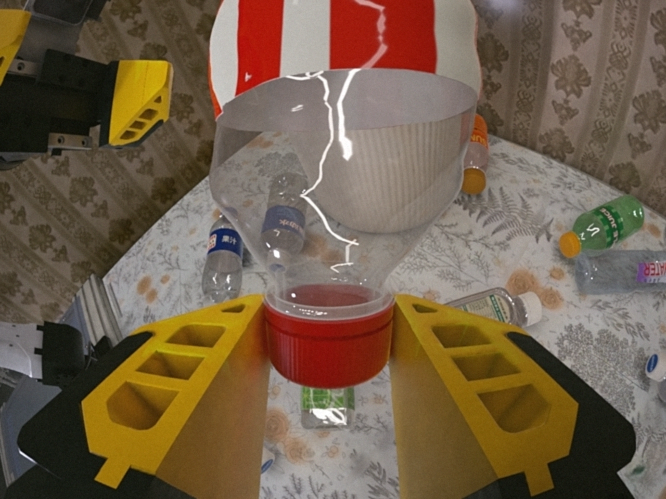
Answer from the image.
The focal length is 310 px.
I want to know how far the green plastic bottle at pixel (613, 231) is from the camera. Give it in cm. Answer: around 26.8 cm
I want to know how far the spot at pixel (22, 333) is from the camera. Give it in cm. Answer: around 23.5 cm
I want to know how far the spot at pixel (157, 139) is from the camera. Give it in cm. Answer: around 56.4 cm
